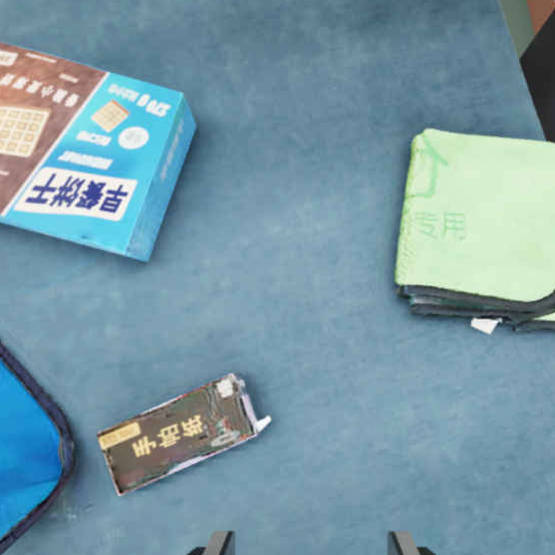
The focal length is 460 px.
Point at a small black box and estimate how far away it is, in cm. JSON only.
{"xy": [172, 440], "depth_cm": 33.6}
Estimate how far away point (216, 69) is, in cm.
41.4
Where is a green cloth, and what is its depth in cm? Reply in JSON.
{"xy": [478, 212], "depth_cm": 37.5}
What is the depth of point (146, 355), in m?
0.38
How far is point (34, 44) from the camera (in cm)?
41.3
